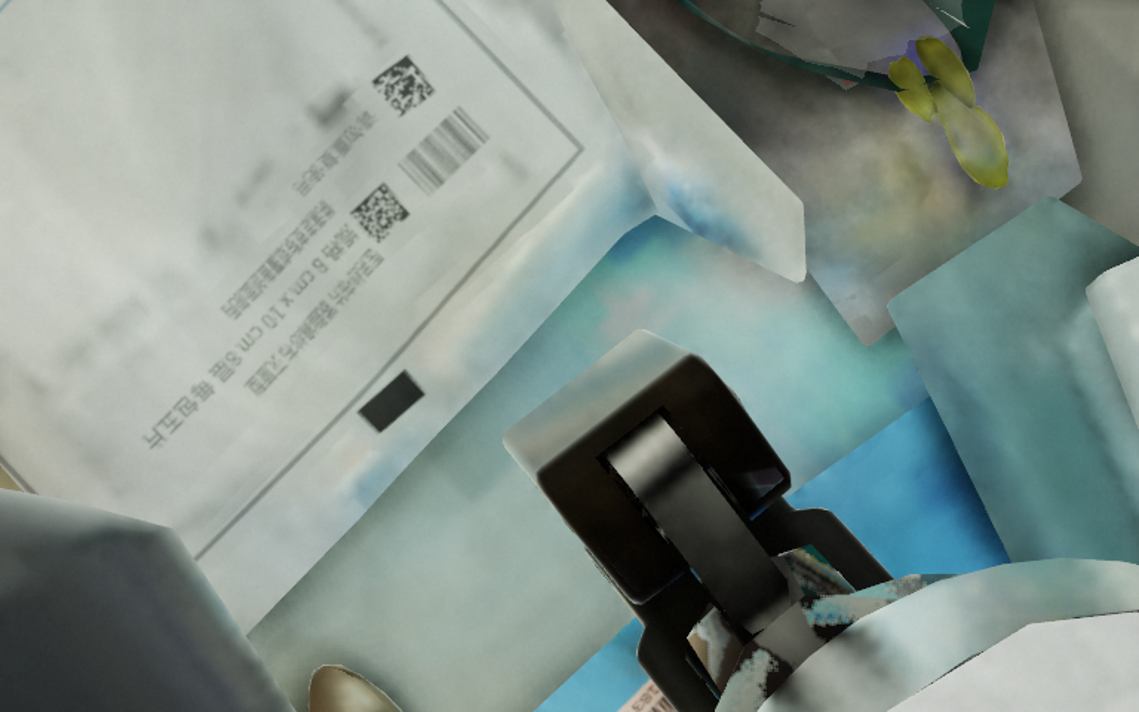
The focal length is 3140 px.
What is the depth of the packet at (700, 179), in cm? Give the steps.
Actual span ≈ 5.3 cm
Endpoints: (575, 50), (800, 281)
Span in pixels = sqrt((800 - 575)^2 + (281 - 50)^2) = 322 px
Distance from the camera = focal length * actual span / span in pixels = 3140 * 5.3 / 322 = 51.7 cm
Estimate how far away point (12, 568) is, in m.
0.21
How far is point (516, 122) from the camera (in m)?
0.51
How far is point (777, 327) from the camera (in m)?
0.54
